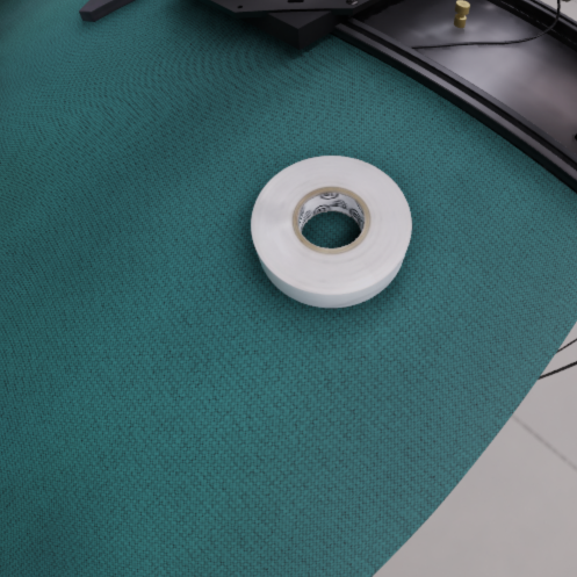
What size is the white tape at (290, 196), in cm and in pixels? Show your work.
Physical span ≈ 7.5 cm
Opposite edges: (251, 231), (410, 231)
Span in pixels = 410 − 251 = 159 px
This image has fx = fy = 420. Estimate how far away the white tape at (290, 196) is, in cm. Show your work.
Depth = focal length × physical span ÷ span in pixels = 420 × 7.5 ÷ 159 = 19.8 cm
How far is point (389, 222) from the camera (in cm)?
19.5
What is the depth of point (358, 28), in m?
0.277
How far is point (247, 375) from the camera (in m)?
0.179
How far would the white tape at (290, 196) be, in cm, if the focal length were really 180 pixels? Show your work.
Depth = focal length × physical span ÷ span in pixels = 180 × 7.5 ÷ 159 = 8.5 cm
